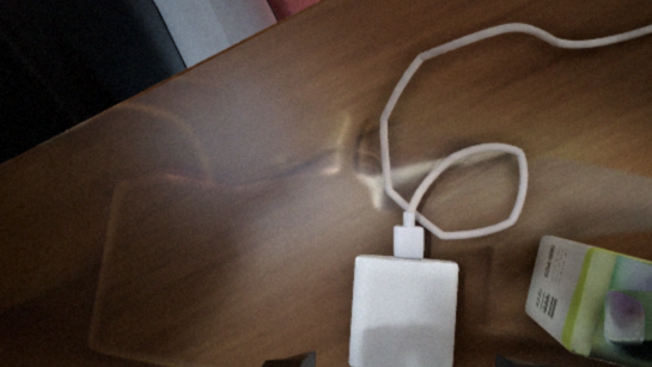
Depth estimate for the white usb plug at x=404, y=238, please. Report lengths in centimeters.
29.3 centimeters
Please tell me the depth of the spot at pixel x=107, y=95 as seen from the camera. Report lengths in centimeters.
72.4 centimeters
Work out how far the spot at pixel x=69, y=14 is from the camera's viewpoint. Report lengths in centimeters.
75.5 centimeters
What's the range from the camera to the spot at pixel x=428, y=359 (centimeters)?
28.5 centimeters
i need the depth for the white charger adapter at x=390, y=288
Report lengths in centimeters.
28.7 centimeters
